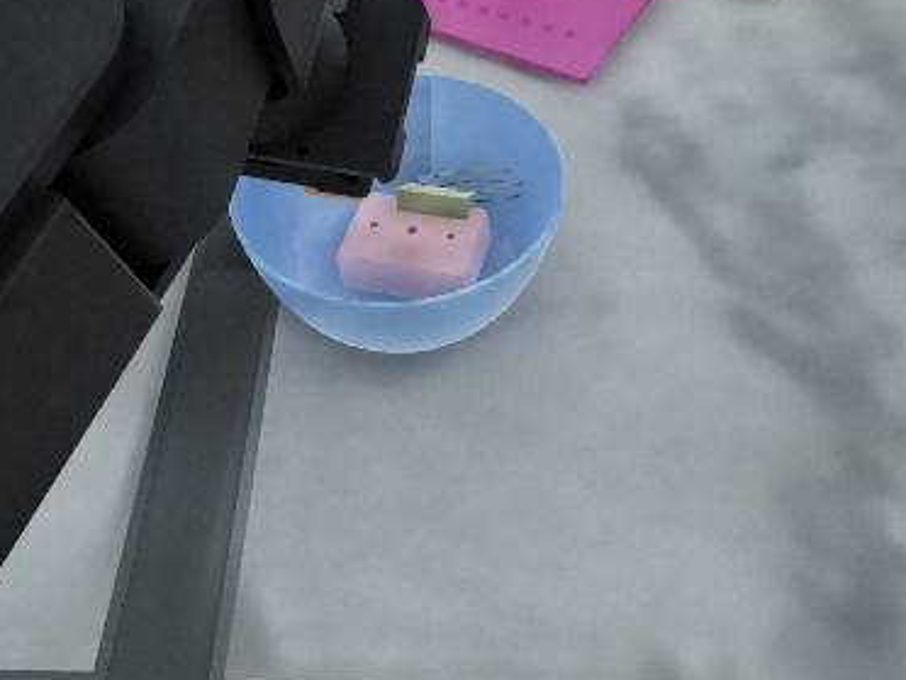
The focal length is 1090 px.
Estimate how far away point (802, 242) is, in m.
0.53
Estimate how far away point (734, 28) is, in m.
0.65
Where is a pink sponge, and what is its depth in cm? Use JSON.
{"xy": [424, 252], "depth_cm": 50.0}
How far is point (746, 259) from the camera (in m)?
0.52
